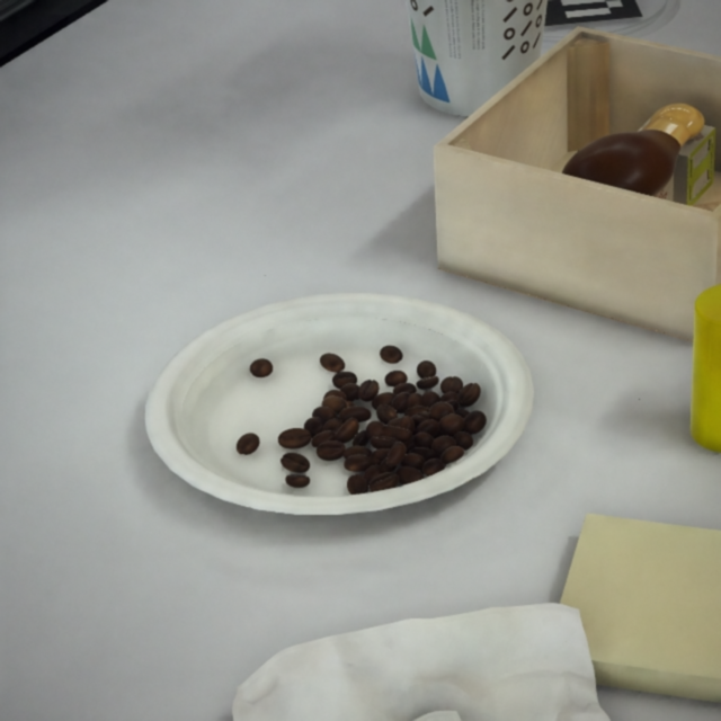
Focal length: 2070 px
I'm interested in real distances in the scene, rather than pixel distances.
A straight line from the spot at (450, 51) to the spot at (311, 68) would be 4.1 inches long.
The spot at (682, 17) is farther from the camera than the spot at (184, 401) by 11.3 inches.
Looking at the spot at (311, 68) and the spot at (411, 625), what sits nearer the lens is the spot at (411, 625).
